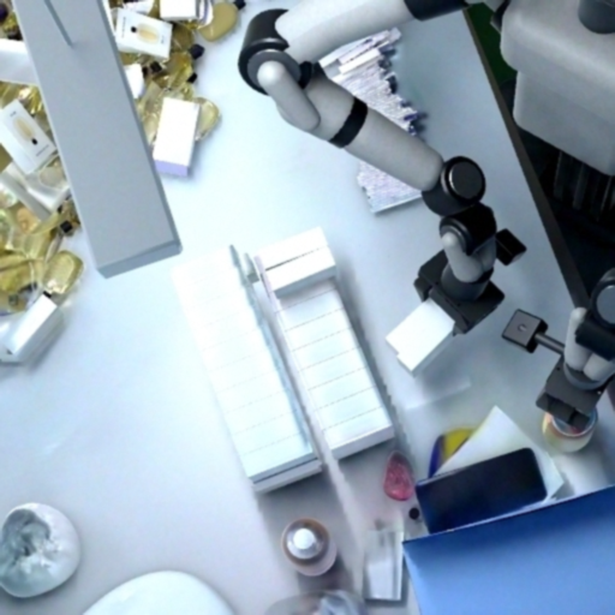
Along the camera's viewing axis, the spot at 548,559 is 2.36 meters out.
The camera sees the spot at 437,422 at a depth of 2.59 meters.
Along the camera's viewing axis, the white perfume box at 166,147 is 2.66 meters out.
